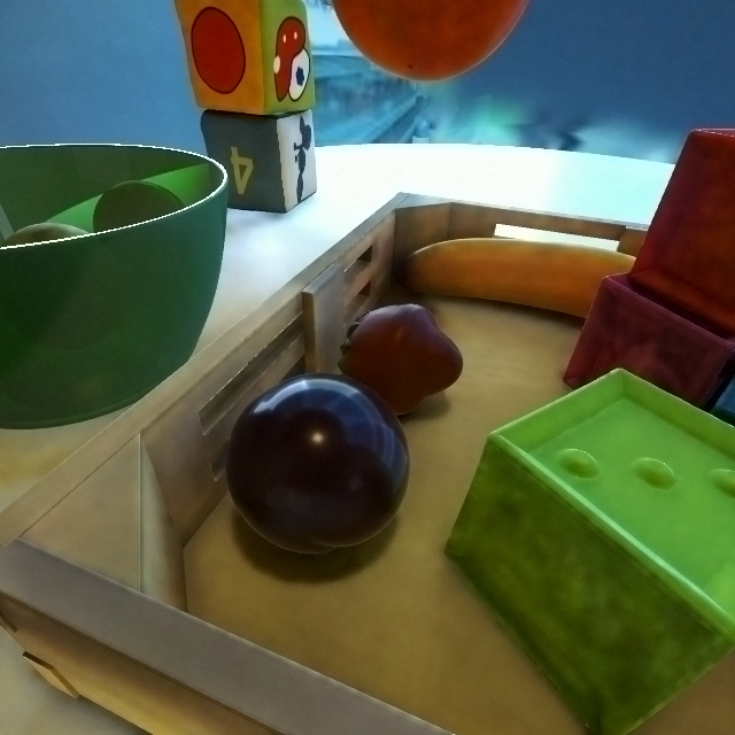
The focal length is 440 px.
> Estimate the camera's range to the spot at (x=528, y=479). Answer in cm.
About 10.2 cm from the camera.
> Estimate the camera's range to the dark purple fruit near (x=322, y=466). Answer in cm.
About 10.8 cm from the camera.
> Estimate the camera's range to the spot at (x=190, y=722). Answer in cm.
About 7.9 cm from the camera.
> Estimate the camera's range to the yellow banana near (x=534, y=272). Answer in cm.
About 24.8 cm from the camera.
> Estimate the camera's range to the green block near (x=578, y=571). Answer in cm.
About 9.4 cm from the camera.
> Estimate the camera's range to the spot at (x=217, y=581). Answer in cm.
About 12.8 cm from the camera.
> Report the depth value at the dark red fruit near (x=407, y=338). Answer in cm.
The camera is 16.7 cm from the dark red fruit near (x=407, y=338).
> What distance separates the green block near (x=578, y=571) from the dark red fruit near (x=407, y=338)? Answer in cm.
Looks like 9.6 cm.
